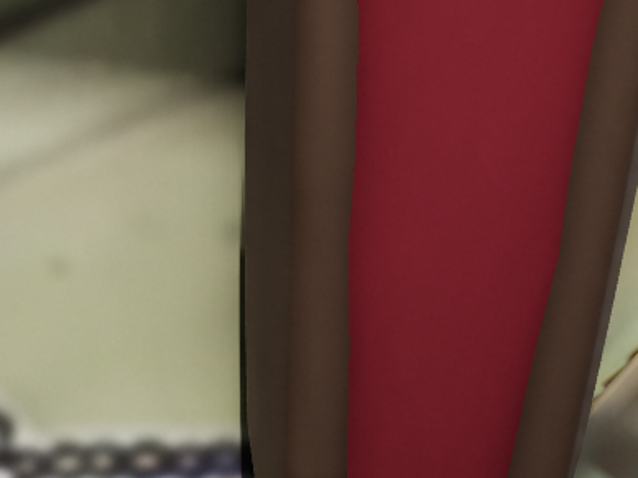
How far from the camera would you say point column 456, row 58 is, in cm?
Roughly 9.6cm from the viewpoint.
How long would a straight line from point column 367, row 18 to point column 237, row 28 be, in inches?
About 1.1in.
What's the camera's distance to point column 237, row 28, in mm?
Depth: 123mm.
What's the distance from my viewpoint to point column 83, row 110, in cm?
About 12.4cm from the camera.
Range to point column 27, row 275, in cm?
Roughly 12.8cm from the viewpoint.
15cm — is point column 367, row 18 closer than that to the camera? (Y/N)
Y.
